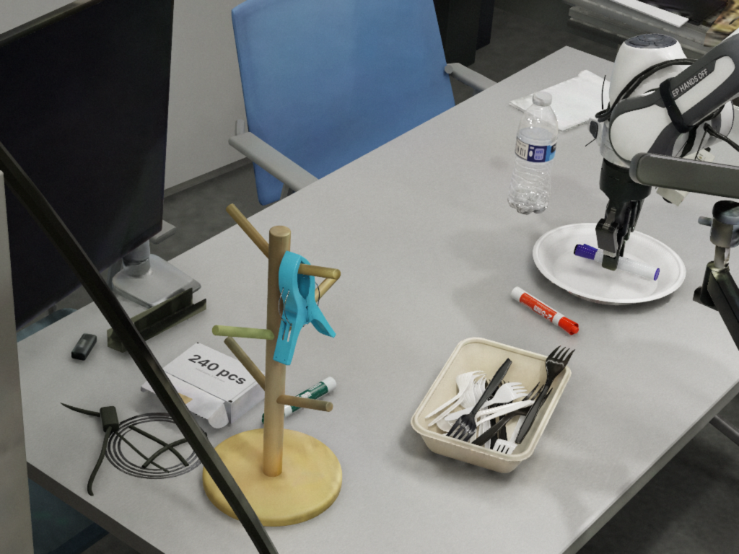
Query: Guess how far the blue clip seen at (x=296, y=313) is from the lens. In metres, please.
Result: 1.57
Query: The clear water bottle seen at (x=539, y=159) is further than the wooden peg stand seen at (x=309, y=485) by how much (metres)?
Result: 0.53
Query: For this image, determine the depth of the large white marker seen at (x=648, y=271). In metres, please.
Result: 2.13
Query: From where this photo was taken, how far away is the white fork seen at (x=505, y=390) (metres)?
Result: 1.88
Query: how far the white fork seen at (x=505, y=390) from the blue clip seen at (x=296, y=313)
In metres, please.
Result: 0.41
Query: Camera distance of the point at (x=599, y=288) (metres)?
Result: 2.14
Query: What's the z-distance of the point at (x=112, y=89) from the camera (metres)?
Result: 1.69
